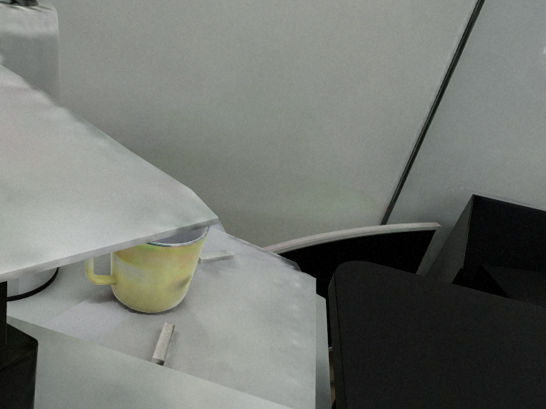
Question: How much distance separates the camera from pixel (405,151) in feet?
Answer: roughly 4.5 feet

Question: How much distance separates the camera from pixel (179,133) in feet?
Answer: roughly 4.1 feet

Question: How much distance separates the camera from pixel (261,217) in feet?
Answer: roughly 4.6 feet

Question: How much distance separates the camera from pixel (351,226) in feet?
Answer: roughly 4.8 feet

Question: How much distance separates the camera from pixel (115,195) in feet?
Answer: roughly 0.6 feet

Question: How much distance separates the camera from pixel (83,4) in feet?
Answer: roughly 3.6 feet

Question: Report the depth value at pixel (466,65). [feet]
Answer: roughly 4.1 feet

